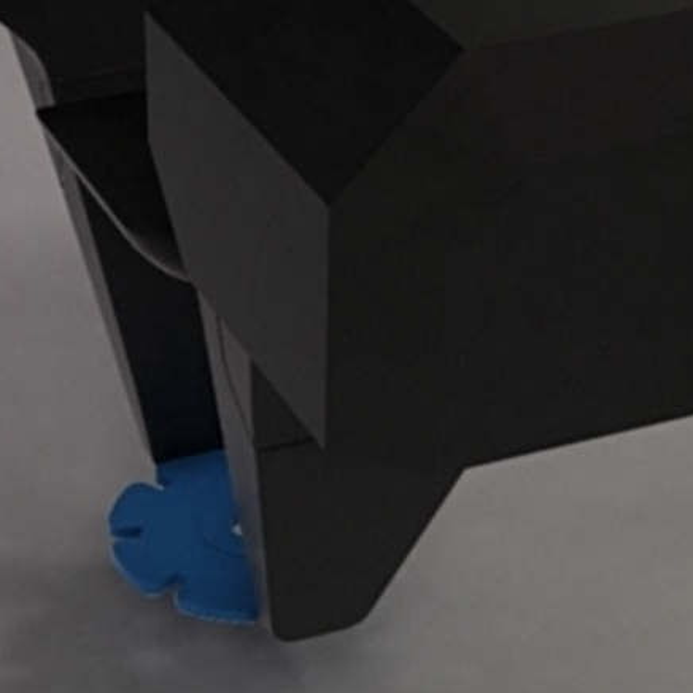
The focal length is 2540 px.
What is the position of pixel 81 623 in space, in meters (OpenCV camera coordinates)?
(-0.031, 0.032, 0.293)

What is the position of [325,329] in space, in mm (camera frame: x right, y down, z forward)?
(-1, -1, 165)

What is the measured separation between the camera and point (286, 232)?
16.8 centimetres

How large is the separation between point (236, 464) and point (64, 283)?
0.116 meters

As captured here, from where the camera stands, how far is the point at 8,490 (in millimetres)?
317

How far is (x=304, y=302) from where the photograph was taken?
6.58 inches

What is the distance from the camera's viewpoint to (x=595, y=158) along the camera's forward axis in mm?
160

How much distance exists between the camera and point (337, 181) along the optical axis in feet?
0.526

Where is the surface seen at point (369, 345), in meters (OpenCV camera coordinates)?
(0.001, 0.000, 0.164)

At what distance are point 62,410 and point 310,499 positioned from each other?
0.290 feet

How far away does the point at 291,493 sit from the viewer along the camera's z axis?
25.1cm

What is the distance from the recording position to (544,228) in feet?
0.527

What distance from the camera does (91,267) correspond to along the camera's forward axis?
11.38 inches

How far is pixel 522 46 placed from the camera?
0.160 metres
